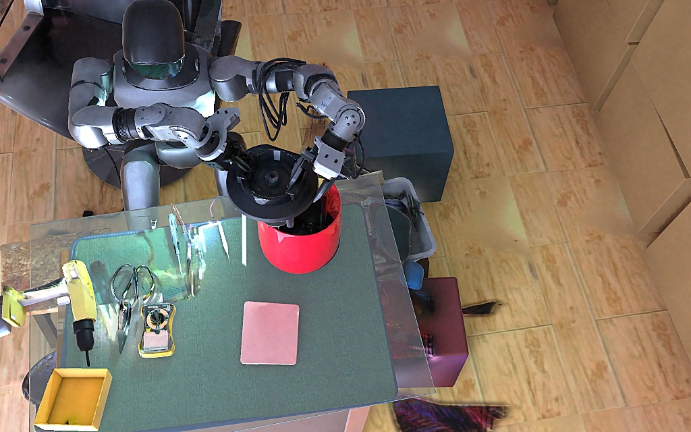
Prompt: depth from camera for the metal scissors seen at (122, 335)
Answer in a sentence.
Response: In this image, the depth of the metal scissors seen at (122, 335) is roughly 1.60 m.

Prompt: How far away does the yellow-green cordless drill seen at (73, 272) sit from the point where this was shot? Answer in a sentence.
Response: The estimated depth of the yellow-green cordless drill seen at (73, 272) from the camera is 1.62 m.

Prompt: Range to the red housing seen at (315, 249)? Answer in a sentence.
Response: Along the camera's viewing axis, the red housing seen at (315, 249) is 1.60 m out.

